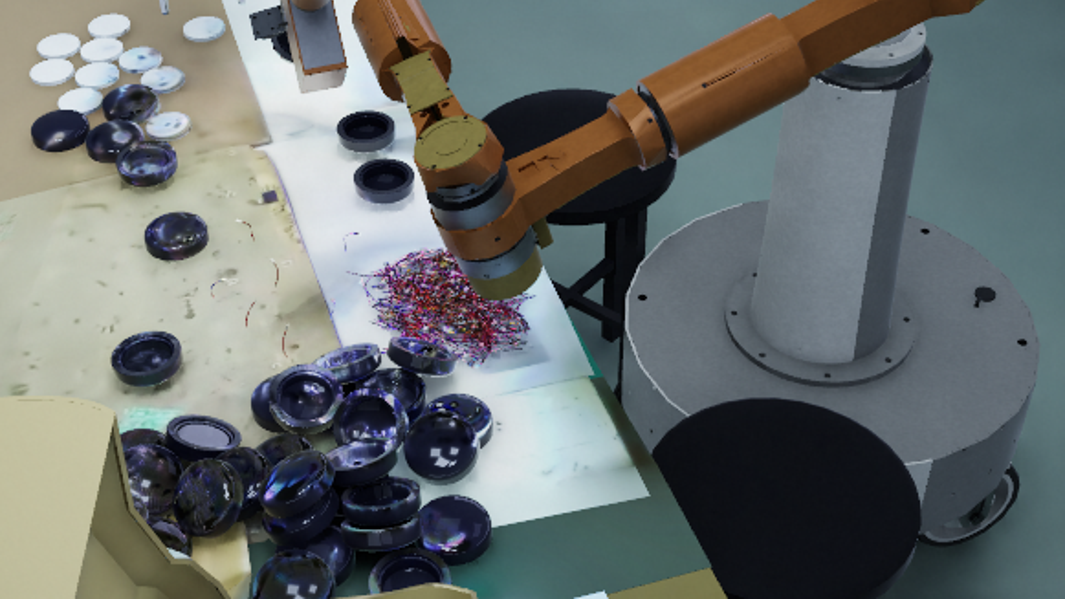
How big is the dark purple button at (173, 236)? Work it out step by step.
Real size ≈ 6.2 cm
Endpoints: (144, 242), (206, 230)
Apparent size = √((206 - 144)² + (242 - 230)²) = 63 px
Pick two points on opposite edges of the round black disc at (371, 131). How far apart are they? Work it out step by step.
Real size ≈ 6.3 cm
Endpoints: (337, 131), (395, 131)
Apparent size = 395 - 337 = 58 px
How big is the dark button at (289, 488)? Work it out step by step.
Real size ≈ 6.2 cm
Endpoints: (267, 511), (324, 455)
Apparent size = √((324 - 267)² + (511 - 455)²) = 80 px
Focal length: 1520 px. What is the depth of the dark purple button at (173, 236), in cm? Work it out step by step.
Depth = focal length · real size / apparent size = 1520 · 6.2 / 63 = 149.6 cm
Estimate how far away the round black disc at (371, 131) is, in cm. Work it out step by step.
Depth = focal length · real size / apparent size = 1520 · 6.3 / 58 = 165.1 cm
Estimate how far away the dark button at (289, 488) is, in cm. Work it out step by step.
Depth = focal length · real size / apparent size = 1520 · 6.2 / 80 = 117.8 cm
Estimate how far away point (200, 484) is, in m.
1.217
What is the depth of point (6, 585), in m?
0.817
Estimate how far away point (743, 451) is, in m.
1.685
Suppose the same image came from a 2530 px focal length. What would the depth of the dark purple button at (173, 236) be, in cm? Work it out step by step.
Depth = focal length · real size / apparent size = 2530 · 6.2 / 63 = 249.0 cm
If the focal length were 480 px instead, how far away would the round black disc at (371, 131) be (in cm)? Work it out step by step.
Depth = focal length · real size / apparent size = 480 · 6.3 / 58 = 52.1 cm
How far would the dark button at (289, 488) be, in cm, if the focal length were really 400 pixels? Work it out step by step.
Depth = focal length · real size / apparent size = 400 · 6.2 / 80 = 31.0 cm
